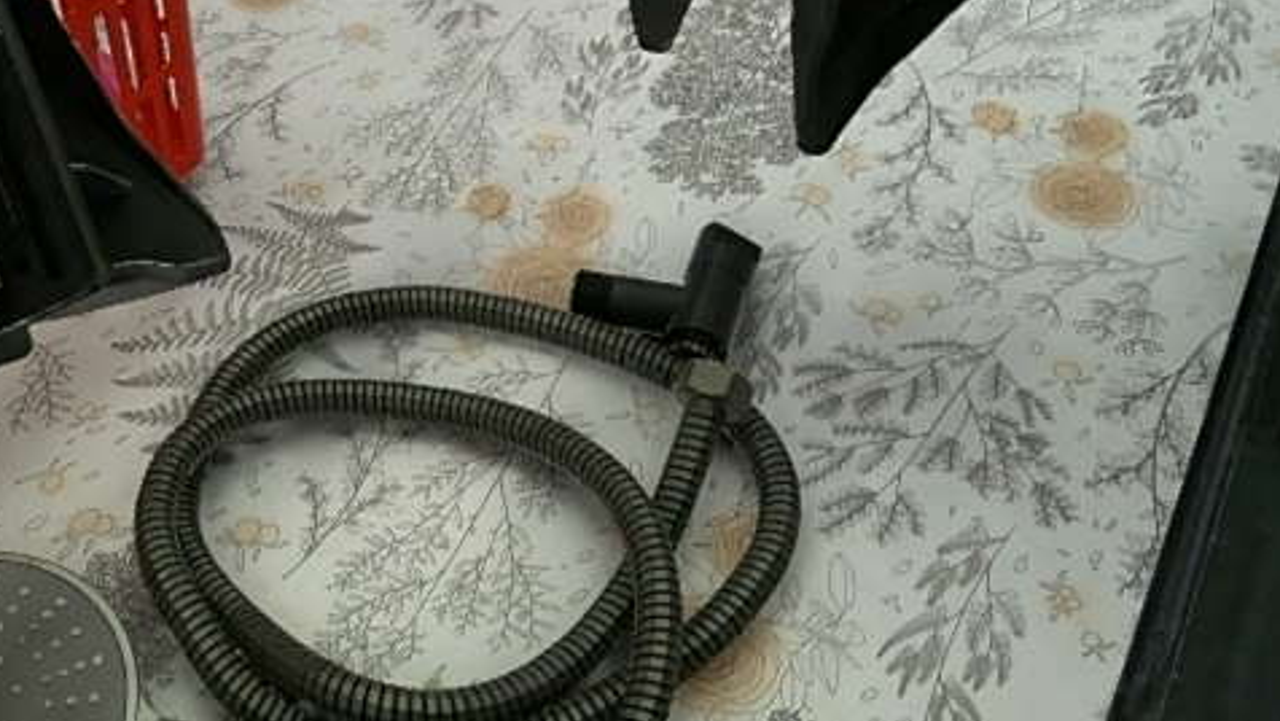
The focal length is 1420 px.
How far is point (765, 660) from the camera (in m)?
0.44
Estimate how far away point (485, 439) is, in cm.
51.4
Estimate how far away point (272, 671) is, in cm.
43.0
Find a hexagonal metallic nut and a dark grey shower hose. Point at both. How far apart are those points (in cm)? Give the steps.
Hexagonal metallic nut: pixel (730, 386), depth ~ 47.4 cm
Dark grey shower hose: pixel (181, 585), depth ~ 45.0 cm
Offset across the image ~ 18.9 cm
Depth offset = 47.4 - 45.0 = 2.4 cm
Total distance = sqrt(offset across the image**2 + depth offset**2) = sqrt(18.9**2 + 2.4**2) = 19.1 cm
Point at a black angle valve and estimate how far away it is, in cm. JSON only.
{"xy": [681, 310], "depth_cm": 52.0}
